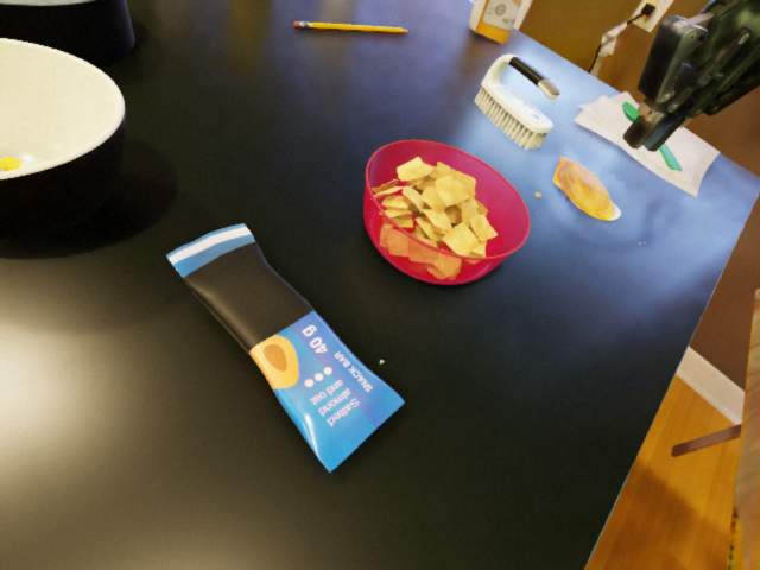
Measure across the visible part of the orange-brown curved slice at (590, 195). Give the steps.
Physical span ~ 8.9 cm
Edge pixels: (558, 163), (614, 219)
Span in the image = sqrt((614 - 558)**2 + (219 - 163)**2) = 79 px
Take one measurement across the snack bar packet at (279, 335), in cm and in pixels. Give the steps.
Physical span ~ 13.7 cm
Edge pixels: (196, 238), (366, 436)
Span in the image = sqrt((366 - 196)**2 + (436 - 238)**2) = 261 px
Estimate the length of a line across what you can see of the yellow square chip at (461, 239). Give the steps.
Physical span ~ 2.0 cm
Edge pixels: (451, 229), (471, 250)
Span in the image = sqrt((471 - 451)**2 + (250 - 229)**2) = 29 px
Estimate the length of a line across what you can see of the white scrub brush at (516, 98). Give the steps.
Physical span ~ 10.2 cm
Edge pixels: (485, 75), (553, 125)
Span in the image = sqrt((553 - 485)**2 + (125 - 75)**2) = 84 px
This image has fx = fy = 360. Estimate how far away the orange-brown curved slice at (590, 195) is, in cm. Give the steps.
Distance = focal length * physical span / span in the image = 360 * 8.9 / 79 = 40.6 cm
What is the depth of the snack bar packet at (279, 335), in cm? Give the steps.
Distance = focal length * physical span / span in the image = 360 * 13.7 / 261 = 18.9 cm
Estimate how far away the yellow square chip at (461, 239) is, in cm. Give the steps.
Distance = focal length * physical span / span in the image = 360 * 2.0 / 29 = 24.8 cm
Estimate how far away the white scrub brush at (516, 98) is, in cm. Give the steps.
Distance = focal length * physical span / span in the image = 360 * 10.2 / 84 = 43.7 cm
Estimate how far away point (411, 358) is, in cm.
21.5
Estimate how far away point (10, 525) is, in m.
0.131
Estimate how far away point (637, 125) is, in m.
0.362
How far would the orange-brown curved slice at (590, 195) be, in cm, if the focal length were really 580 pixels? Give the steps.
Distance = focal length * physical span / span in the image = 580 * 8.9 / 79 = 65.3 cm
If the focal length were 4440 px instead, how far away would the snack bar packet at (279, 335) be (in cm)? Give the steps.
Distance = focal length * physical span / span in the image = 4440 * 13.7 / 261 = 233.1 cm
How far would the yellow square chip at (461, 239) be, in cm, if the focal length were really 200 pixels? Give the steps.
Distance = focal length * physical span / span in the image = 200 * 2.0 / 29 = 13.8 cm
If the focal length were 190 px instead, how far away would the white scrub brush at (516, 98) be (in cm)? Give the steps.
Distance = focal length * physical span / span in the image = 190 * 10.2 / 84 = 23.1 cm
